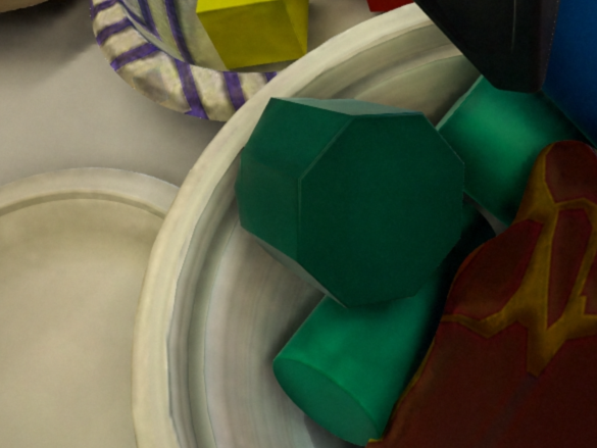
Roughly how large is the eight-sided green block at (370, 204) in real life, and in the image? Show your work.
Real size ~ 4.9 cm
Edges: (235, 197), (462, 210)
Size in the image = sqrt((462 - 235)**2 + (210 - 197)**2) = 227 px
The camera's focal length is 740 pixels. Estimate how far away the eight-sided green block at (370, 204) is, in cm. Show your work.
Distance from the camera = focal length * real size / size in the image = 740 * 4.9 / 227 = 16.0 cm
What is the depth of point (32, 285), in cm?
23.5
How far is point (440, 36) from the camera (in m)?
0.178
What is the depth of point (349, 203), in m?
0.143
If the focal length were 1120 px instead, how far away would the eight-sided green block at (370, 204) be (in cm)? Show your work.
Distance from the camera = focal length * real size / size in the image = 1120 * 4.9 / 227 = 24.2 cm
